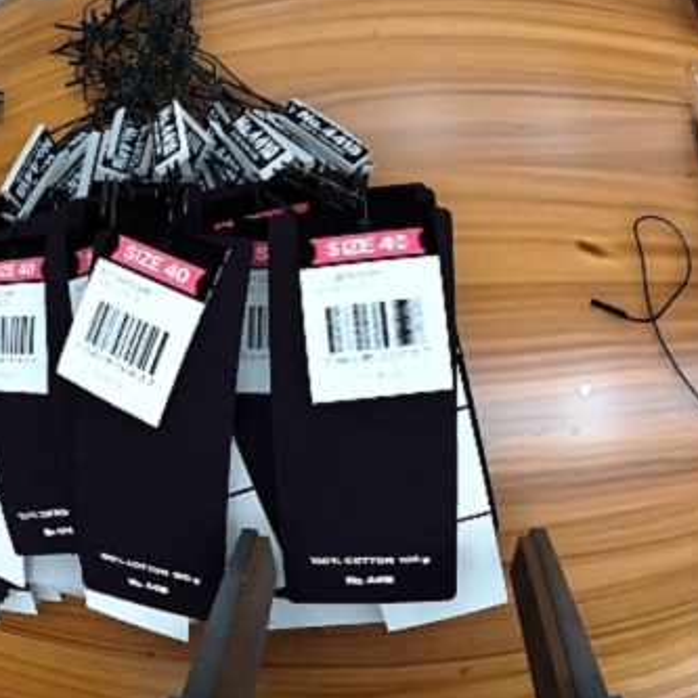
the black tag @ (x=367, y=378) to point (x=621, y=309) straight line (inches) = 4
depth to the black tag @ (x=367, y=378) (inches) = 5
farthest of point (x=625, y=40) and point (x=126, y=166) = point (x=625, y=40)
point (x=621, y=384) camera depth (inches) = 6
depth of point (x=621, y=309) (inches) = 6
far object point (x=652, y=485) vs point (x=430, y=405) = point (x=652, y=485)
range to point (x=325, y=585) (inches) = 5
